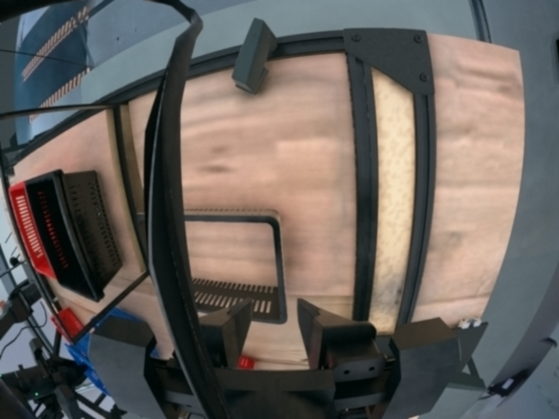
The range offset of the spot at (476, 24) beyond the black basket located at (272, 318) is 35.6 cm.
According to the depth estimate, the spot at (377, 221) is 21.3 cm from the camera.
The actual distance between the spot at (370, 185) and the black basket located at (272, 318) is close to 15.7 cm.
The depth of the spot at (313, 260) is 24.6 cm.
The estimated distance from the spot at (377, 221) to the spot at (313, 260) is 7.6 cm.
